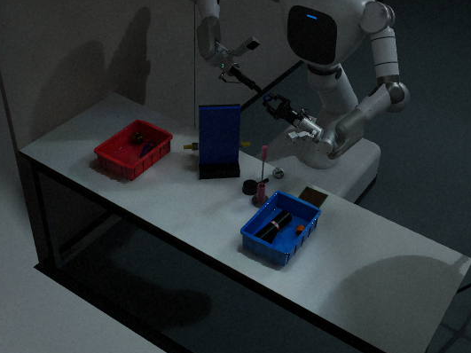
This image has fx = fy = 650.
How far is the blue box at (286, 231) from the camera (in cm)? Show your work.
Physical span ≈ 18.3 cm
Edges: (259, 210), (302, 244)
Span in the image = √((302 - 259)² + (244 - 210)²) = 55 px
Depth = focal length × physical span / span in the image = 650 × 18.3 / 55 = 216.3 cm
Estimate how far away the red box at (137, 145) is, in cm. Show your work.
Physical span ≈ 25.1 cm
Edges: (107, 169), (160, 128)
Span in the image = √((160 - 107)² + (169 - 128)²) = 67 px
Depth = focal length × physical span / span in the image = 650 × 25.1 / 67 = 243.5 cm
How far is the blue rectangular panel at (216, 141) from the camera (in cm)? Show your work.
Physical span ≈ 14.6 cm
Edges: (198, 142), (239, 140)
Span in the image = √((239 - 198)² + (142 - 140)²) = 41 px
Depth = focal length × physical span / span in the image = 650 × 14.6 / 41 = 231.5 cm
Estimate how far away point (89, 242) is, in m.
2.90
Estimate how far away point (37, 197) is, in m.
2.55
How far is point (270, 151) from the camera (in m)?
3.12
